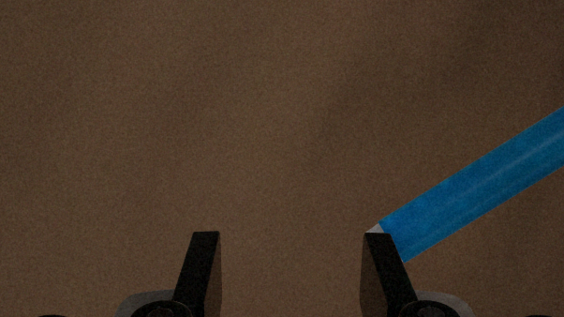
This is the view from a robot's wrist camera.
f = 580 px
The camera sees the blue felt pen at a depth of 16.9 cm.
The sideways and vertical offset from the gripper's axis to the blue felt pen is 5.4 cm to the right and 1.4 cm up.
Measured at the fingertips, my distance to the point at (313,180) is 19.1 cm.
Along the tool axis, the point at (304,100) sits beyond the tool tip by 19.8 cm.
Projected onto the approach axis, the distance from the fingertips to the point at (350,199) comes to 18.2 cm.
